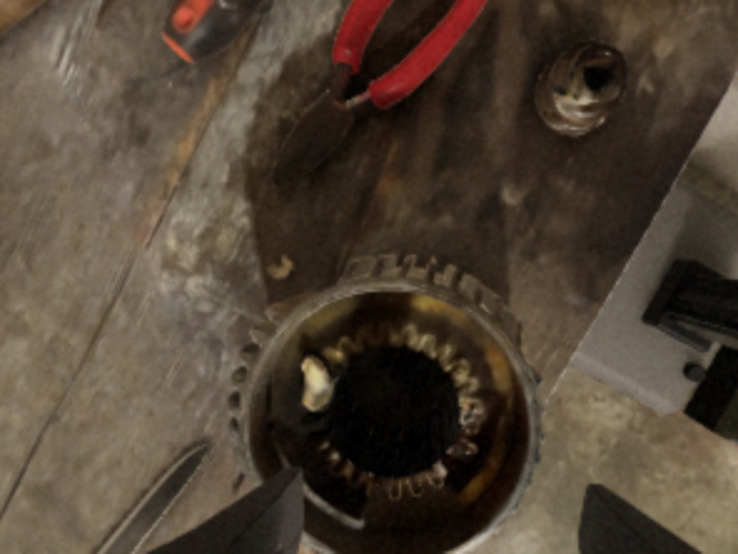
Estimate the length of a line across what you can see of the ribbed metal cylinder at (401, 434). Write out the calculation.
Real span ≈ 13.2 cm
Edge pixels: (322, 289), (466, 552)
Span in the image = √((466 - 322)² + (552 - 289)²) = 300 px
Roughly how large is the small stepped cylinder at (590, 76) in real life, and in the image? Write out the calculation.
Real span ≈ 5.7 cm
Edge pixels: (546, 122), (618, 49)
Span in the image = √((618 - 546)² + (122 - 49)²) = 103 px
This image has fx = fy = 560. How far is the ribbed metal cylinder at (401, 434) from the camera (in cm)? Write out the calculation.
Depth = focal length × real span / span in the image = 560 × 13.2 / 300 = 24.6 cm
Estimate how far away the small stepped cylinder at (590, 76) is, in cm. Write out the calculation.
Depth = focal length × real span / span in the image = 560 × 5.7 / 103 = 31.0 cm
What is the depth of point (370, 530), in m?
0.274
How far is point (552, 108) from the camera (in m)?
0.334
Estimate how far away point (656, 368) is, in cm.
124.3
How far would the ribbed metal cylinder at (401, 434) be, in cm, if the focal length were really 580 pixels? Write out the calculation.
Depth = focal length × real span / span in the image = 580 × 13.2 / 300 = 25.5 cm
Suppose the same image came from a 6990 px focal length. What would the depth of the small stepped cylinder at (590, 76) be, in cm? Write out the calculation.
Depth = focal length × real span / span in the image = 6990 × 5.7 / 103 = 386.8 cm
